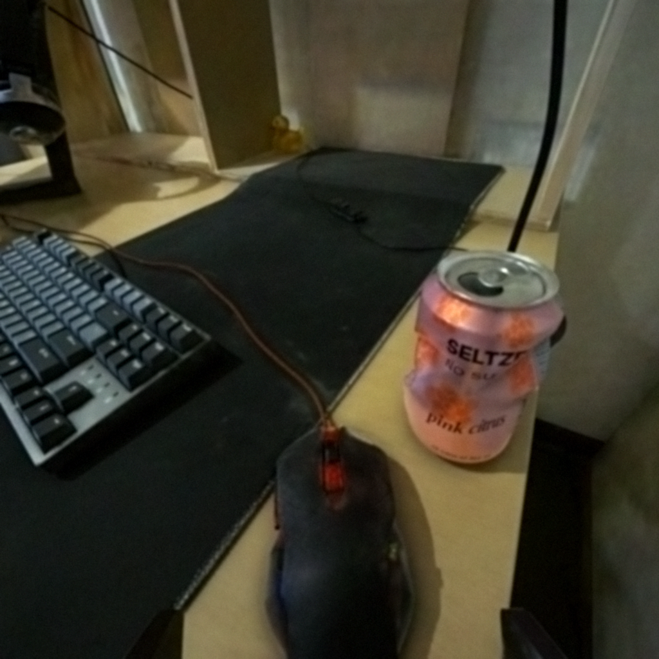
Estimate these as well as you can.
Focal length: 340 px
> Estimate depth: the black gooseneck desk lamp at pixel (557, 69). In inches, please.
7.8 in from the camera.
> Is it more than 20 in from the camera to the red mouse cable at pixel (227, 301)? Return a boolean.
false
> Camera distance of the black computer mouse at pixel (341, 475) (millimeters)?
Looks like 187 mm.
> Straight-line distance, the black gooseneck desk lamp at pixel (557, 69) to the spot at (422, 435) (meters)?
0.230 m or so.
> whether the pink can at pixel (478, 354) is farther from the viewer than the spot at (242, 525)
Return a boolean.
false
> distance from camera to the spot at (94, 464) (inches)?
Maybe 8.8 in.
